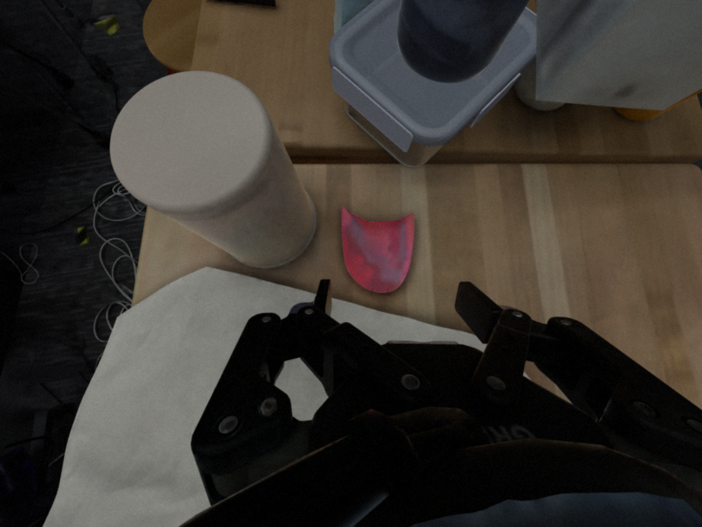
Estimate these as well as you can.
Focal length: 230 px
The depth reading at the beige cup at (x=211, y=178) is 11.2 cm.
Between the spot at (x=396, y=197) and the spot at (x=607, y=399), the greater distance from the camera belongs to the spot at (x=396, y=197).
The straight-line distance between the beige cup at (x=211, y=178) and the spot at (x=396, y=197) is 17.5 cm.
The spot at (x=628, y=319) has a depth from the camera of 22.2 cm.
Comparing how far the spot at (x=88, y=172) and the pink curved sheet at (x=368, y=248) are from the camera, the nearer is the pink curved sheet at (x=368, y=248).
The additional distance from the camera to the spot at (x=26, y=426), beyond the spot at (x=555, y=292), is 82.8 cm.
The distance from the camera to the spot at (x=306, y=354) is 11.1 cm.
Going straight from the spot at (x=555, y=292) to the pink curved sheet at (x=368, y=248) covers 18.8 cm.
